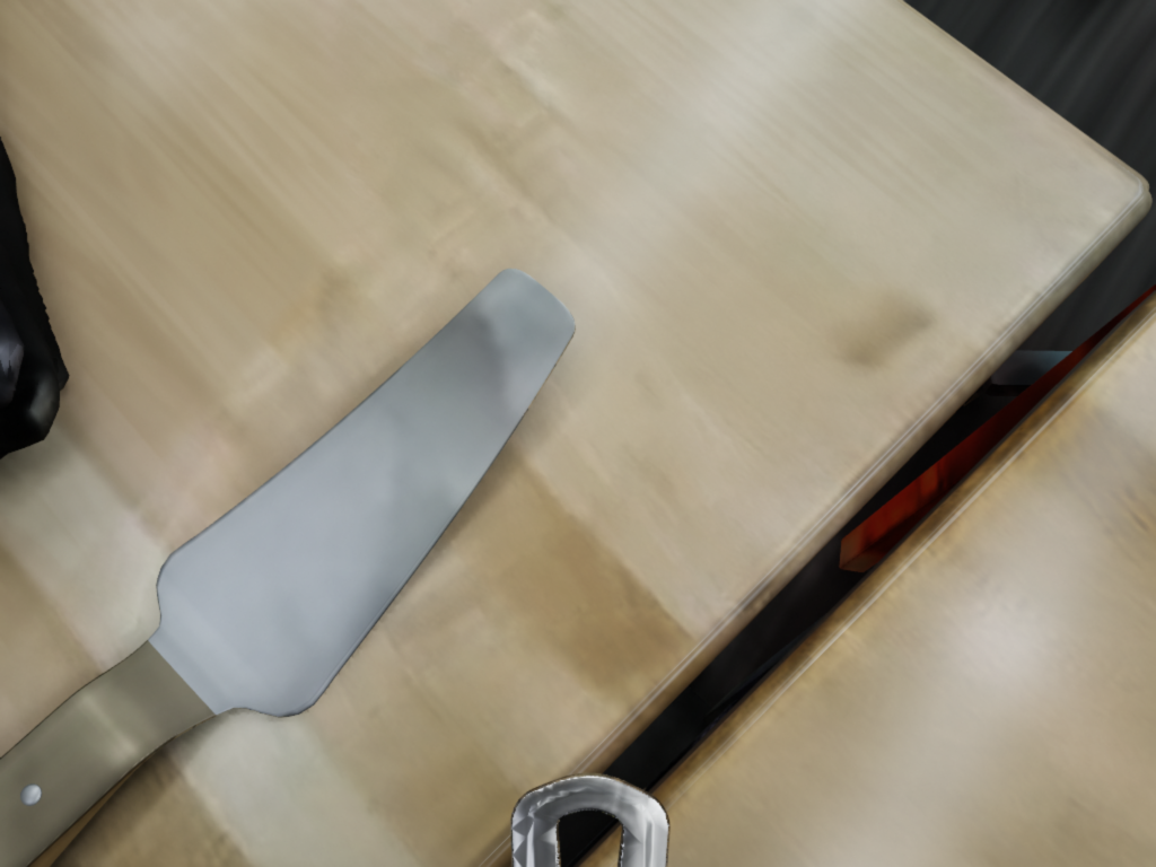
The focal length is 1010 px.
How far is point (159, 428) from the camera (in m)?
0.254
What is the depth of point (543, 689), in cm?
23.1
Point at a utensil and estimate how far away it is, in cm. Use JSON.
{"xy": [444, 428], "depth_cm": 24.3}
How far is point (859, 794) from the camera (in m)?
0.223
